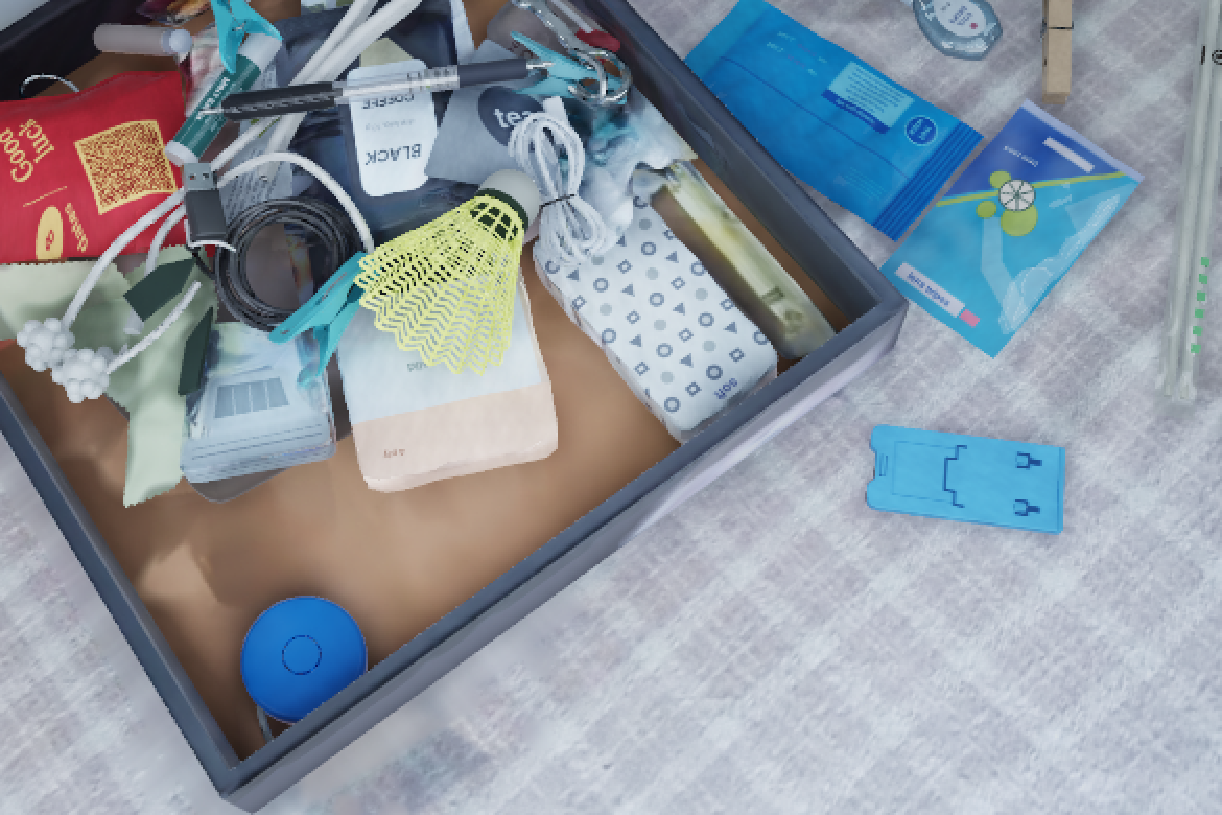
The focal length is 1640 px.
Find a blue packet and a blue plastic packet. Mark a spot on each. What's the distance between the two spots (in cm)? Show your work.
Blue packet: at (1045, 212), depth: about 70.2 cm
Blue plastic packet: at (771, 65), depth: about 74.6 cm
Gap in the image plane: about 12.8 cm
Depth gap = 74.6 - 70.2 = 4.4 cm
Distance = sqrt(gap in the image plane^2 + depth gap^2) = sqrt(12.8^2 + 4.4^2) = 13.5 cm
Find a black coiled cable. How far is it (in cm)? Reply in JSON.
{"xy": [205, 191], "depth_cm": 66.8}
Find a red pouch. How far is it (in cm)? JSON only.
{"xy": [53, 145], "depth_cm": 71.1}
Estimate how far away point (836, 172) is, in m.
0.722
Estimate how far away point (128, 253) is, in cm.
70.6
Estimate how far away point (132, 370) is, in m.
0.681
